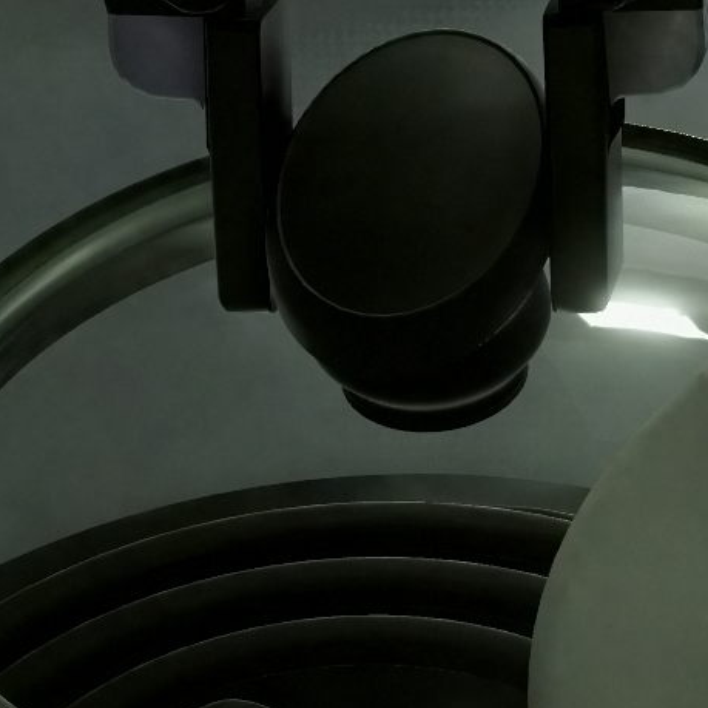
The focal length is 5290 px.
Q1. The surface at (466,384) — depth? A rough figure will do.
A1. It's about 65 centimeters away.

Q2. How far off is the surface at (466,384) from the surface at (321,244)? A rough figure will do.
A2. My estimate is 3 centimeters.

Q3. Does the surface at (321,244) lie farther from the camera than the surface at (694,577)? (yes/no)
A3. Yes

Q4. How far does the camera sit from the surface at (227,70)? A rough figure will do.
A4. 64 centimeters or so.

